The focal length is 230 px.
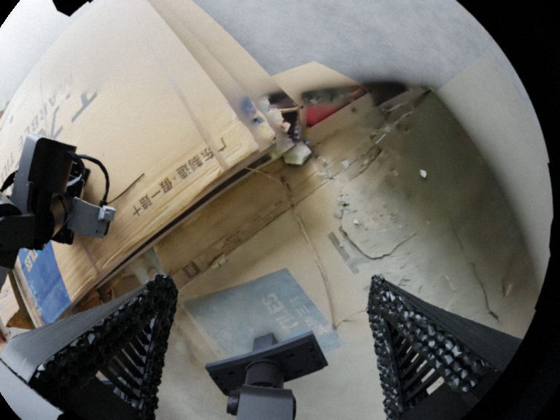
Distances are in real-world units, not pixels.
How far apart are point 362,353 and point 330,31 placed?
0.791 m

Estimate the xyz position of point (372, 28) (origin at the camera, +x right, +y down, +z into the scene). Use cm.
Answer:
(25.4, -49.4, 45.5)

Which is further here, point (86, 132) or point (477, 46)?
point (477, 46)

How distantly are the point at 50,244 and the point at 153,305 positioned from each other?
1.764ft

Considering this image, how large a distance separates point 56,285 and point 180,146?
1.493 feet

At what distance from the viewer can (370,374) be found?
444 millimetres

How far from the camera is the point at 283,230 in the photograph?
43.9 centimetres

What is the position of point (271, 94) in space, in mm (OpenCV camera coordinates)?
(-16, -223, 407)

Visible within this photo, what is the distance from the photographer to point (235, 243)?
44.3 centimetres

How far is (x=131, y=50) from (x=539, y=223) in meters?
1.338

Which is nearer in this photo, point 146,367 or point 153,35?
point 146,367

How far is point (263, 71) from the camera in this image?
1.333ft

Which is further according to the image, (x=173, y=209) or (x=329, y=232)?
(x=329, y=232)

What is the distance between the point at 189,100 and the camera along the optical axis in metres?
0.344

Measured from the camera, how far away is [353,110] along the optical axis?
445mm

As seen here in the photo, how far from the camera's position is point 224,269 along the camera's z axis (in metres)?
0.444

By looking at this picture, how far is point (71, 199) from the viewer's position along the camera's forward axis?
0.812ft
